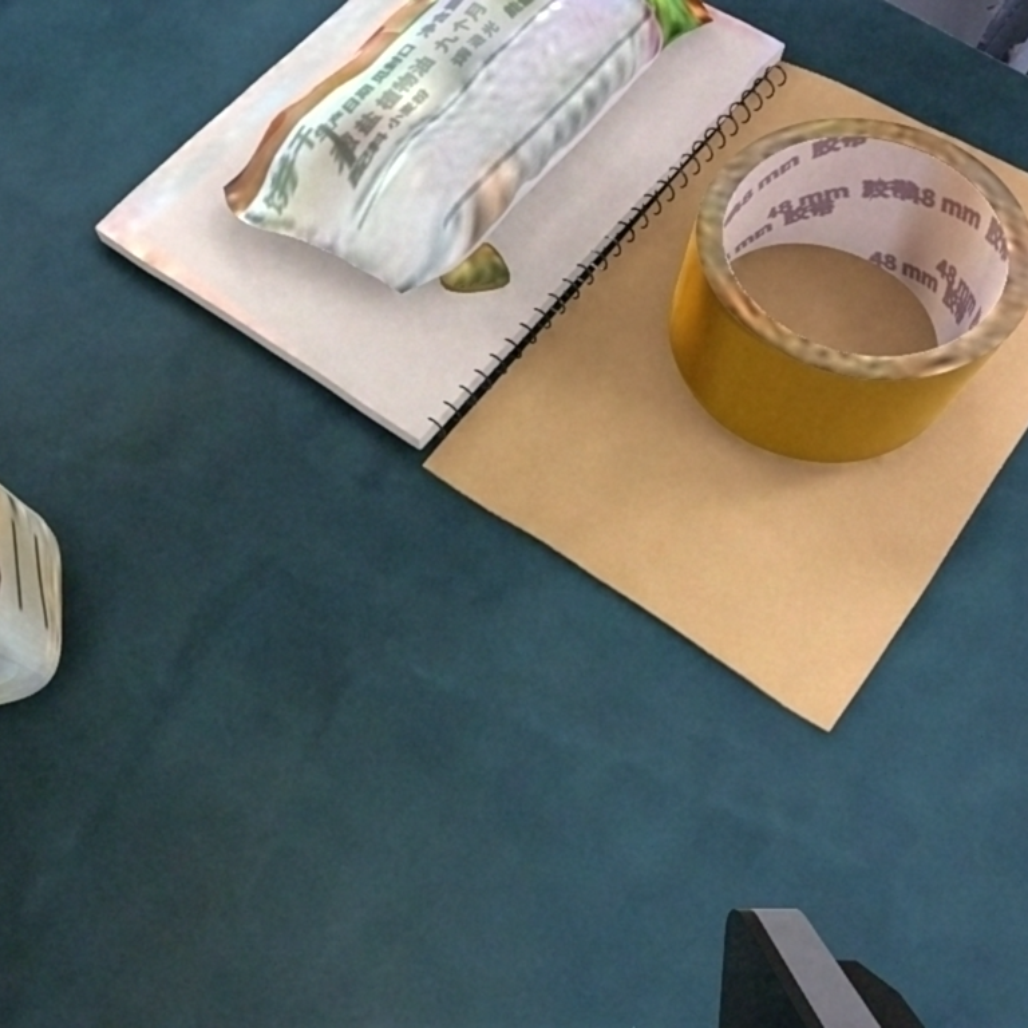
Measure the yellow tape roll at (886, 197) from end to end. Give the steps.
Physical span ~ 9.1 cm
Opposite edges: (716, 175), (962, 390)
Span in the image = sqrt((962 - 716)**2 + (390 - 175)**2) = 327 px
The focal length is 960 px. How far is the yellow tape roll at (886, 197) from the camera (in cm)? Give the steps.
Depth = focal length * physical span / span in the image = 960 * 9.1 / 327 = 26.7 cm
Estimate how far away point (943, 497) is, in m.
0.28
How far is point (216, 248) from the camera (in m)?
0.34
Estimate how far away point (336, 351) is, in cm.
31.6
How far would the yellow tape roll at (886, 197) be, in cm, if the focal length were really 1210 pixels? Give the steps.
Depth = focal length * physical span / span in the image = 1210 * 9.1 / 327 = 33.7 cm
